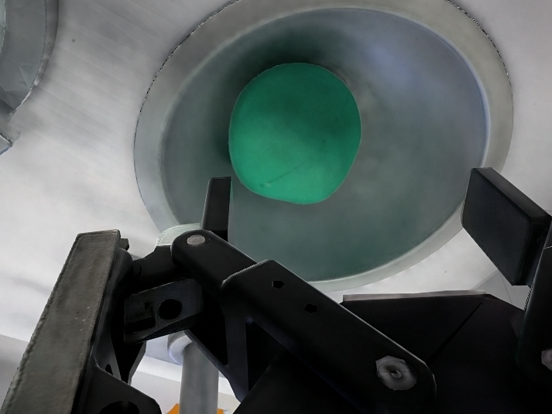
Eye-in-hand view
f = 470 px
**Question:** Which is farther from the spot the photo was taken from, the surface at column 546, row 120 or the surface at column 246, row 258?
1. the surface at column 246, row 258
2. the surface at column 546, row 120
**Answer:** 2. the surface at column 546, row 120

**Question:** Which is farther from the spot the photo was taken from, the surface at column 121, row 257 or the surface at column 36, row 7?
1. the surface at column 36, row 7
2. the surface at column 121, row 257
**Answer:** 1. the surface at column 36, row 7

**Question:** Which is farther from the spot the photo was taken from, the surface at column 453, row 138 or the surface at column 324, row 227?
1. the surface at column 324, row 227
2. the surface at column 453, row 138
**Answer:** 1. the surface at column 324, row 227

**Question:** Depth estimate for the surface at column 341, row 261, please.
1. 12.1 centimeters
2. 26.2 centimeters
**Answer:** 2. 26.2 centimeters

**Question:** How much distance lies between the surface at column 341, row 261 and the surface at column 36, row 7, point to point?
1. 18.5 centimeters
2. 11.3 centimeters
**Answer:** 1. 18.5 centimeters

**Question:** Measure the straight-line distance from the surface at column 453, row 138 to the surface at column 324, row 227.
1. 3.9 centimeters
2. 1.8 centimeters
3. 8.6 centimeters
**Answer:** 3. 8.6 centimeters

